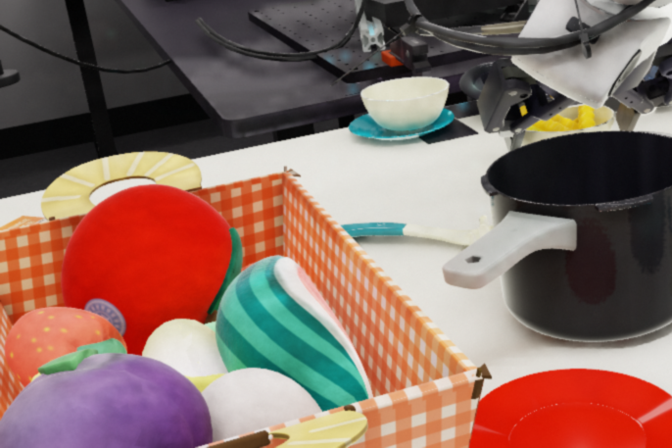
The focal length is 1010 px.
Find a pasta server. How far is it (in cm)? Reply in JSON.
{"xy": [352, 229], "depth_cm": 70.2}
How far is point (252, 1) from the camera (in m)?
1.60
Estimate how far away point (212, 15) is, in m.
1.53
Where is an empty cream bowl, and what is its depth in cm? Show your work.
Pixel: (406, 109)
Edges: (364, 104), (444, 104)
Span in the image = 444 − 364 = 80 px
Actual span ≈ 7.3 cm
Distance from the camera = focal length × actual span ÷ span in the image = 1010 × 7.3 ÷ 80 = 92.2 cm
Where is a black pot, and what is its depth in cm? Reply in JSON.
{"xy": [630, 252], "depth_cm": 50.3}
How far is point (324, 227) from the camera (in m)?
0.48
